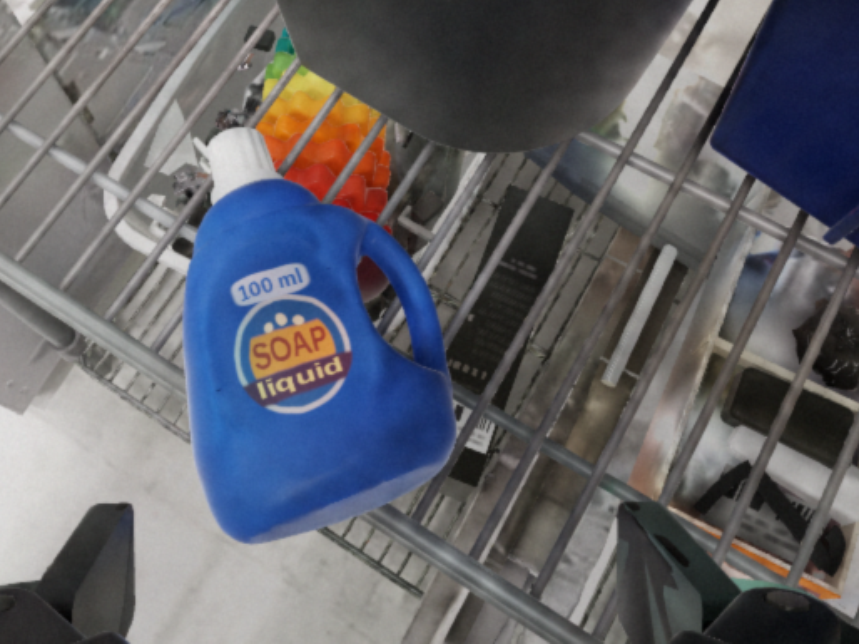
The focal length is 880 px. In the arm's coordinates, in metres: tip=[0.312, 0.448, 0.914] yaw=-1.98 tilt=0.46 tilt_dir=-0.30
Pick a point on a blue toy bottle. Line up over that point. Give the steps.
Blue toy bottle: pixel (256, 352)
Going straight down, the gripper lands at: (387, 585)
Offset right in the image ≈ -0.032 m
Offset up in the image ≈ 0.048 m
Image right, in the arm's axes = (cos(yaw), sin(yaw)) = (cos(-1.98), sin(-1.98)) = (-0.398, -0.917)
Image up, in the arm's axes = (-sin(yaw), cos(yaw)) = (0.917, -0.398)
Move = offset right × image right + offset up × image up = -0.032 × (-0.398, -0.917) + 0.048 × (0.917, -0.398) = (0.057, 0.010) m
Target = tip + move = (0.312, 0.448) + (0.057, 0.010) = (0.369, 0.458) m
Length of the move = √(0.057² + 0.010²) = 0.058 m
Lined up to begin with (within 0.02 m)? 0.058 ≥ 0.02, so no
